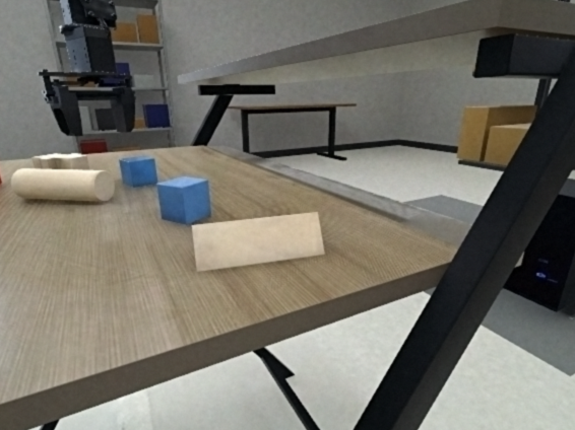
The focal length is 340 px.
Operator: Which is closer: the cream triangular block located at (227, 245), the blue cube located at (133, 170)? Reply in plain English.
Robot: The cream triangular block is the nearer one.
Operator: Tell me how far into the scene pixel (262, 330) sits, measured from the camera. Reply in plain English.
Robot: 15.4 centimetres.
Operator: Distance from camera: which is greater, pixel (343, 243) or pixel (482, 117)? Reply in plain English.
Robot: My answer is pixel (482, 117).
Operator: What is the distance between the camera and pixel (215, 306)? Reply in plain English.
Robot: It's about 16.3 centimetres away.
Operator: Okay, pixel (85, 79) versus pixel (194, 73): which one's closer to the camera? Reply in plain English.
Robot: Pixel (85, 79) is the nearer one.
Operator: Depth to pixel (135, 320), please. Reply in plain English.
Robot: I'd estimate 15.3 centimetres.
